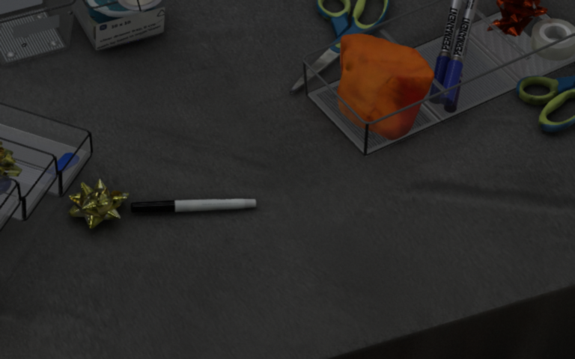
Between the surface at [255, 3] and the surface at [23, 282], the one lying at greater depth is the surface at [255, 3].
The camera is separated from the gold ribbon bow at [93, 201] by 2.00 meters.
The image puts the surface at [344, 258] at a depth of 2.00 meters.
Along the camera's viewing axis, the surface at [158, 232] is 2.02 meters out.
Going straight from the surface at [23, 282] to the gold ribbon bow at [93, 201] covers 0.11 meters.
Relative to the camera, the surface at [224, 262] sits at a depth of 1.99 meters.
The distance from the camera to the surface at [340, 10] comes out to 2.28 meters.
